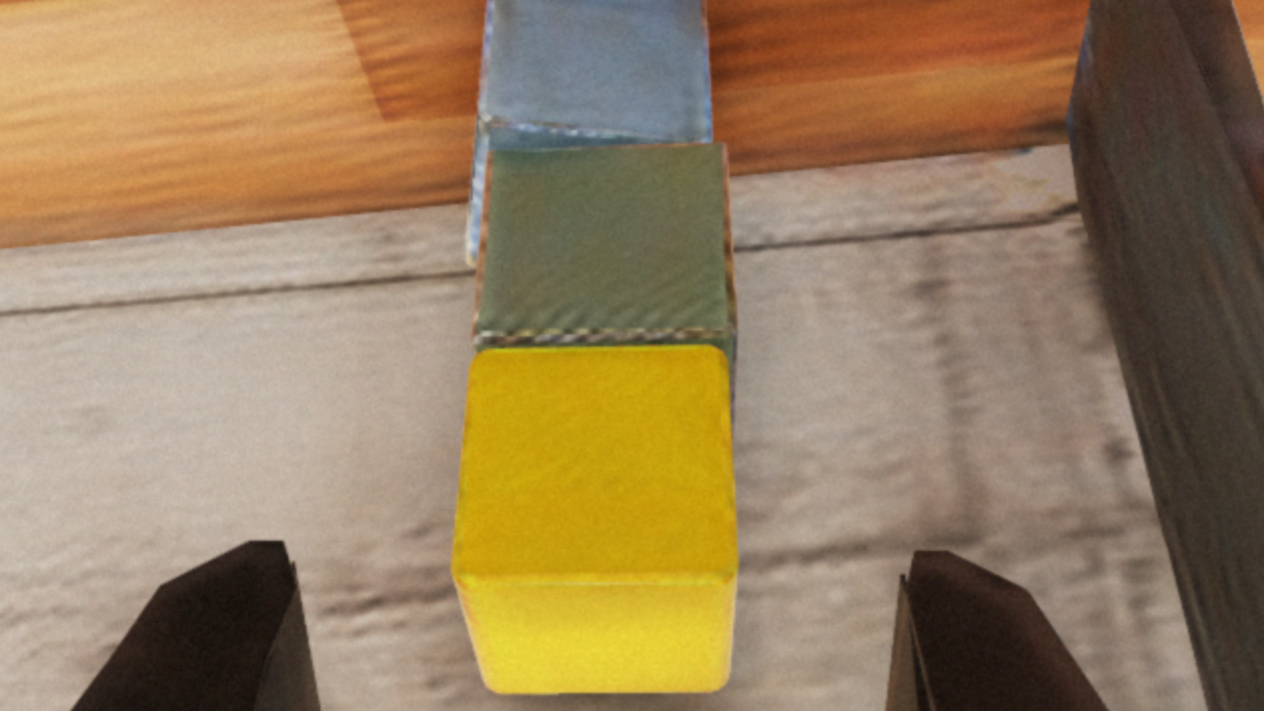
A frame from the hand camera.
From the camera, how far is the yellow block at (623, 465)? The yellow block at (623, 465) sits about 14.3cm away.
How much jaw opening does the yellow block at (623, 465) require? Roughly 2.9cm.
